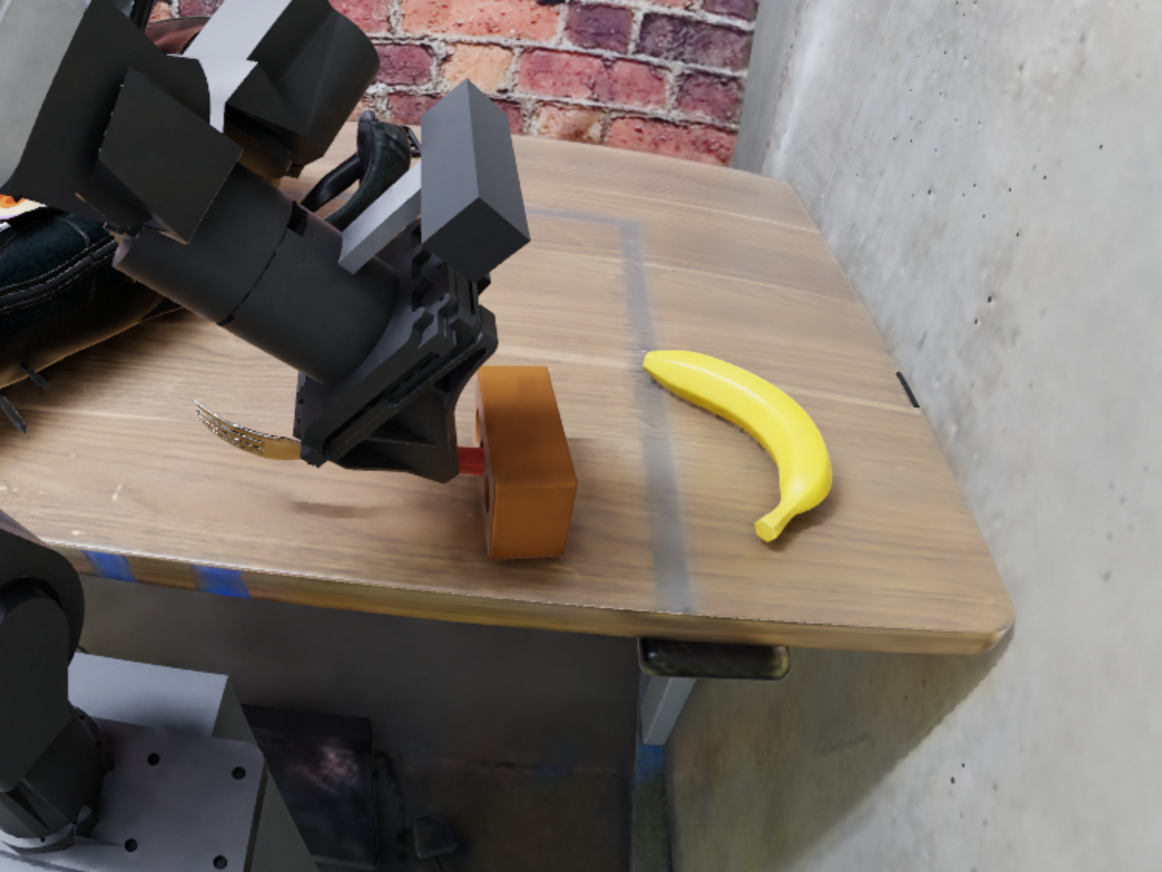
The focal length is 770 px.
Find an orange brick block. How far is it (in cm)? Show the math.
Location: (505, 429)
Edge pixels: (484, 466), (570, 455)
Apparent size = √((570 − 484)² + (466 − 455)²) = 87 px
Real size ≈ 4.3 cm
Depth = focal length × real size / apparent size = 770 × 4.3 / 87 = 38.1 cm
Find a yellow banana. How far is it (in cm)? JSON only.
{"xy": [792, 443], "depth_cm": 46.3}
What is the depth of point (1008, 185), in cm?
47.1
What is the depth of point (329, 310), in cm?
26.4
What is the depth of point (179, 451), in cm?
39.8
